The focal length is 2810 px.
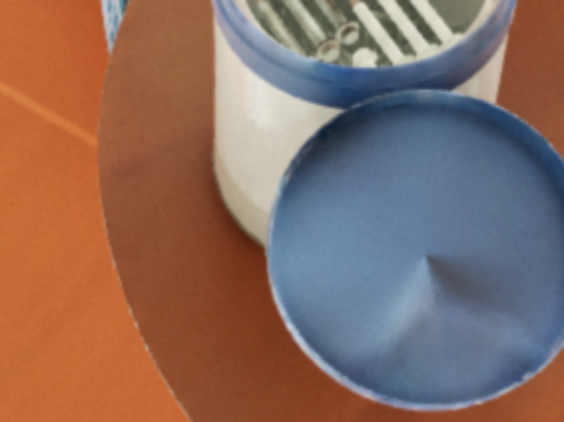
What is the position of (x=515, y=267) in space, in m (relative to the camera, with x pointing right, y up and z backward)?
(0.099, -0.024, -1.198)

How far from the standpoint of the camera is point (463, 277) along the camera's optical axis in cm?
119.5

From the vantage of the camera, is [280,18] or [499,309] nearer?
[499,309]

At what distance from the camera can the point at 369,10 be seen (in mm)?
1295

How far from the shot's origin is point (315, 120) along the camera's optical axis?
4.002ft

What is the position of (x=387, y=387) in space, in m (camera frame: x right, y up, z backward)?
(0.044, -0.074, -1.182)

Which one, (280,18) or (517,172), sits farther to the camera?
(280,18)

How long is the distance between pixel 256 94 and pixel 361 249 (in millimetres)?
89

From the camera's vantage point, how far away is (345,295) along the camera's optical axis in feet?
3.901

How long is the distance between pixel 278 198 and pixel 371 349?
7.5 centimetres

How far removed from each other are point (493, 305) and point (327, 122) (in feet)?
0.345

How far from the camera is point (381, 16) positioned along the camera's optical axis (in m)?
1.299

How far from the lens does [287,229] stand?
1.193m

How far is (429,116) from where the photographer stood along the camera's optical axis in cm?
120.9

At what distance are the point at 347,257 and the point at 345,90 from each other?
71 mm

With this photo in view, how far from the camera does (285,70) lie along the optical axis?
1197mm
